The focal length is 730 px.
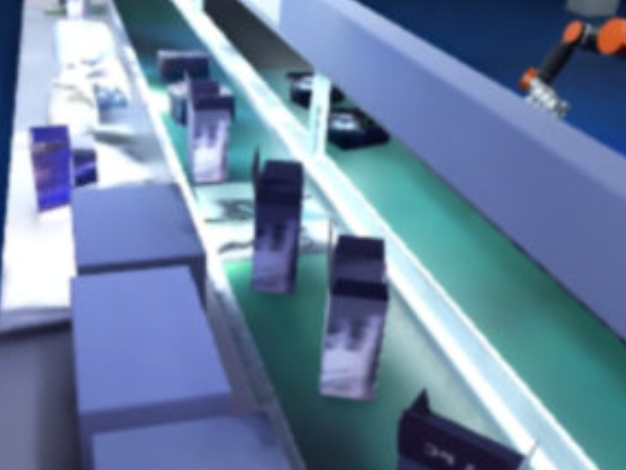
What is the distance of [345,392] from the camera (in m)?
1.652

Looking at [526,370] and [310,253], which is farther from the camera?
[310,253]

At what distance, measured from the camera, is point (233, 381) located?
165.5cm

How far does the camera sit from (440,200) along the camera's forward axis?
2.587 metres

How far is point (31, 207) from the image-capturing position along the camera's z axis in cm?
228.2

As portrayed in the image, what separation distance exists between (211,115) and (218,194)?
0.885ft

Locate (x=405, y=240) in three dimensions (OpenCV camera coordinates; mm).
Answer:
(282, 16, 2319)

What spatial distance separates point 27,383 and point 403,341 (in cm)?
90.7

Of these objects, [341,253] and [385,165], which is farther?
[385,165]

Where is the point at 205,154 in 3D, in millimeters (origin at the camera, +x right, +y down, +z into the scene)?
(-375, -280, 2517)

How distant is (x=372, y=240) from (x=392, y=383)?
339mm

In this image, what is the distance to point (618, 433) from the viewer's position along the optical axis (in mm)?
1654

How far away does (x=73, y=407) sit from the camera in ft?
5.009

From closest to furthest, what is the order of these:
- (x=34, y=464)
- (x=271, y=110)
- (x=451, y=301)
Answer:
1. (x=34, y=464)
2. (x=451, y=301)
3. (x=271, y=110)

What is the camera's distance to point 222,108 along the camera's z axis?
2451mm

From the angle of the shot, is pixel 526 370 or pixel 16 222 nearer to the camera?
pixel 526 370

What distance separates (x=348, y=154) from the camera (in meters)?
2.885

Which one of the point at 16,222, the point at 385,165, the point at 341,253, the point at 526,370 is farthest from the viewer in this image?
the point at 385,165

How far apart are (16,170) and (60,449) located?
1.393 m

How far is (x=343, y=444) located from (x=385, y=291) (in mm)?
332

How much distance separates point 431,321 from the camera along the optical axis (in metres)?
1.893

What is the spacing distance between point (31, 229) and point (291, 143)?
1.095 m

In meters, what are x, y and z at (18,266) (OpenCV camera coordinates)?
(-0.827, 0.090, 1.976)
